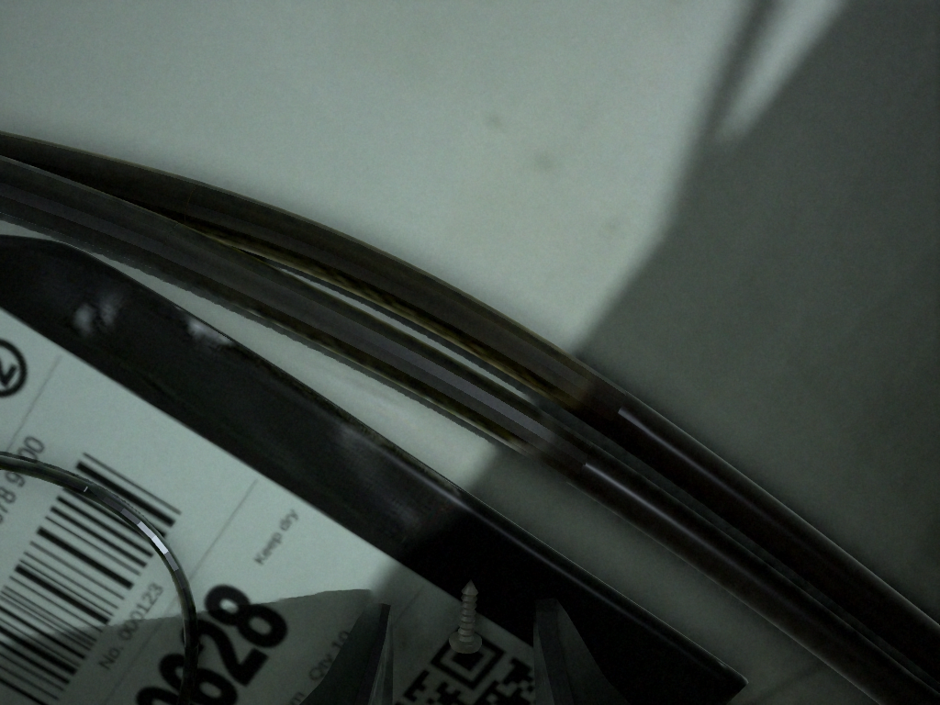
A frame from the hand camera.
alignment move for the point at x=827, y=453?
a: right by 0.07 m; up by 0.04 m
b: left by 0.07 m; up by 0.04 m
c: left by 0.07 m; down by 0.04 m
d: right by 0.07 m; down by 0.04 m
a
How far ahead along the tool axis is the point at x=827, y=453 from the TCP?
0.01 m
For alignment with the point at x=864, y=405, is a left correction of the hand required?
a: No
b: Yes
a
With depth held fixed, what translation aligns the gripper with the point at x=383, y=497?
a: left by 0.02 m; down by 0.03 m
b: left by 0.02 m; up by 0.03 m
b
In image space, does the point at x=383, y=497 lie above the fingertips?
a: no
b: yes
b
